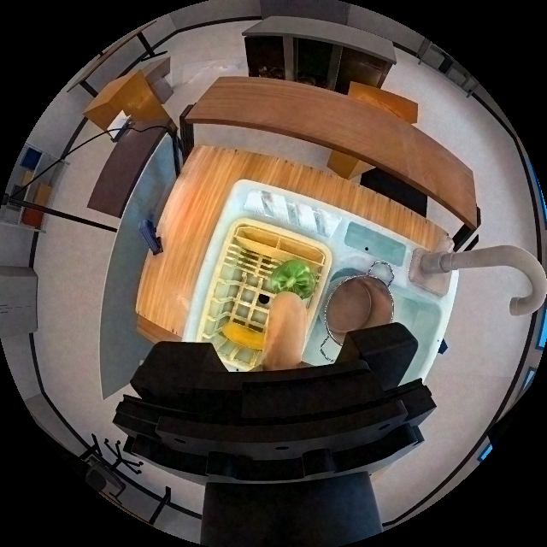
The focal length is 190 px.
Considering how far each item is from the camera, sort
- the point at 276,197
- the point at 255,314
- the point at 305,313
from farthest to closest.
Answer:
the point at 255,314 > the point at 276,197 > the point at 305,313

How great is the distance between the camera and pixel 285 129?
0.243 m

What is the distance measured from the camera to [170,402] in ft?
0.126

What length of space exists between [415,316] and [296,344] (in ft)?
0.899

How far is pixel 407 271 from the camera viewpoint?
22.3 centimetres

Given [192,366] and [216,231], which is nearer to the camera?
[192,366]

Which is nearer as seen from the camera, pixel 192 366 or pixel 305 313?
pixel 192 366

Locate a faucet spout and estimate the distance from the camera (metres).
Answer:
(438,260), 0.176 metres

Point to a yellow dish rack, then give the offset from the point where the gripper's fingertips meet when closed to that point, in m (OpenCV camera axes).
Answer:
[290, 249], offset (0.017, -0.109, 0.108)

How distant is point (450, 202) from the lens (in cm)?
22.3

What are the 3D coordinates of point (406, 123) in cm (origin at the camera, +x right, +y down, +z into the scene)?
(25.7, -29.0, 23.0)

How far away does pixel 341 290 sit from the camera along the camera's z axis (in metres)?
0.281

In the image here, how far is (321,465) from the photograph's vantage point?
2.3 centimetres

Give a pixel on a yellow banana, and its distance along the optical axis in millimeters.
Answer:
[247,334], 253 millimeters

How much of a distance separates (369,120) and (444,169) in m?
0.168

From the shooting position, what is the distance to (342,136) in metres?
0.237

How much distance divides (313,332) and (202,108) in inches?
17.68

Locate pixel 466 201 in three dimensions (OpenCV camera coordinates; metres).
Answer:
(0.370, -0.139, 0.220)

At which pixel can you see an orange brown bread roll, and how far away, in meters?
(280, 329), 0.139 meters

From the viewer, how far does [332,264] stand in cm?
23.0
